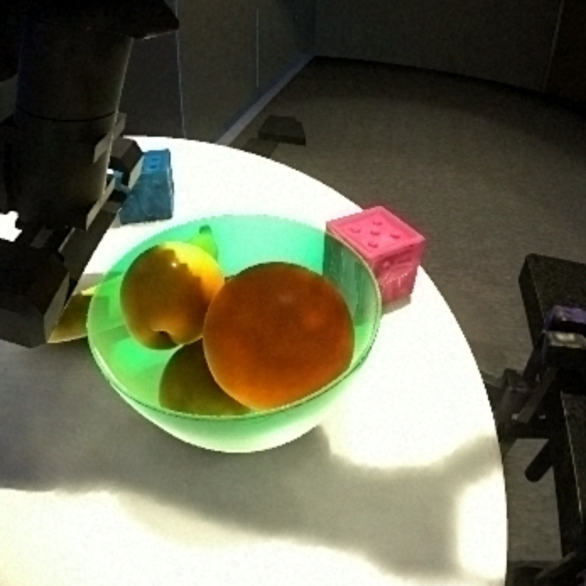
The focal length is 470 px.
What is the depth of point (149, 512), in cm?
22.3
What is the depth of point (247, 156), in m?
0.553
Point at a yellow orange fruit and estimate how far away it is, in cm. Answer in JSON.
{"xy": [156, 306], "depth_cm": 21.8}
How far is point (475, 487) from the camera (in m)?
0.247
